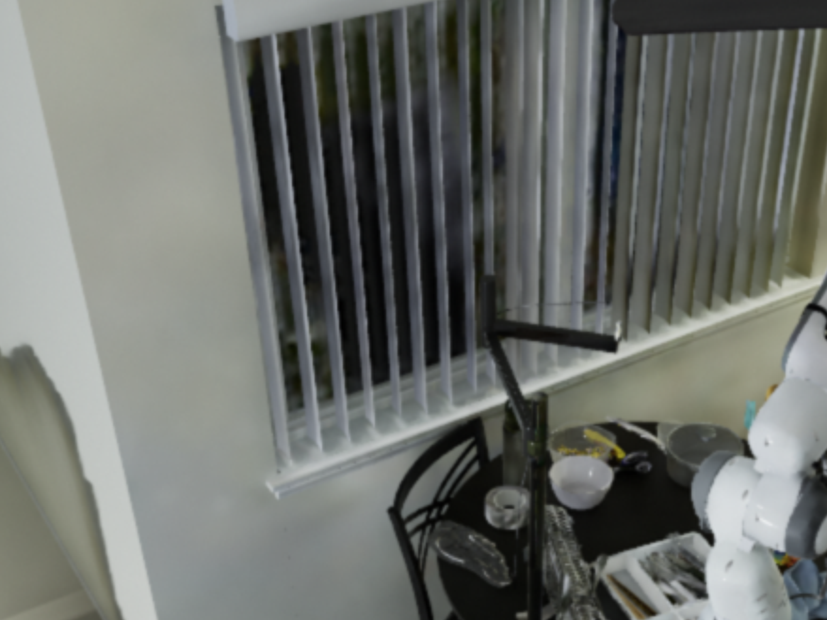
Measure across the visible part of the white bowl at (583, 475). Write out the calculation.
Physical span: about 15.9 cm
Edges: (550, 482), (612, 482)
Span in pixels = 612 - 550 = 62 px
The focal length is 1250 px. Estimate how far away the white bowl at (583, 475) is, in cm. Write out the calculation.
Distance = focal length * physical span / span in pixels = 1250 * 15.9 / 62 = 320.6 cm
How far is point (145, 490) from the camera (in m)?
2.901
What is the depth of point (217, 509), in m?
3.044
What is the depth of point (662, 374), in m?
3.693
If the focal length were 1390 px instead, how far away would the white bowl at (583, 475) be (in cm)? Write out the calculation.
Distance = focal length * physical span / span in pixels = 1390 * 15.9 / 62 = 356.5 cm
